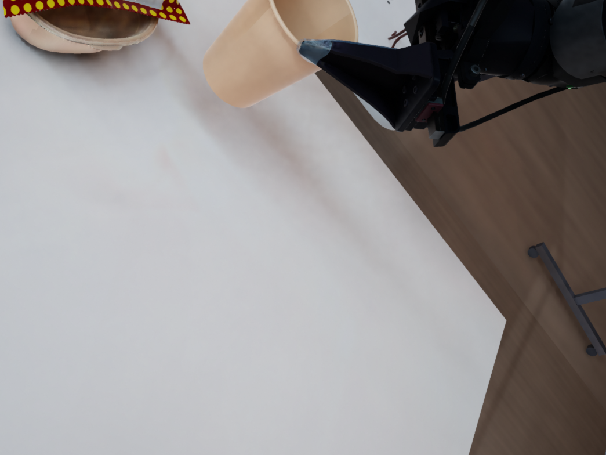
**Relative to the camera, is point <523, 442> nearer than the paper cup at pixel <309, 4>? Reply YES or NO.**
NO

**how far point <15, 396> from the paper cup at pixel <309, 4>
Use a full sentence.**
distance from point <15, 396> to the paper cup at pixel <309, 4> is roughly 31.5 cm

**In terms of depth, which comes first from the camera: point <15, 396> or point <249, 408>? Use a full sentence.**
Of point <15, 396> and point <249, 408>, the shallower in depth is point <15, 396>.

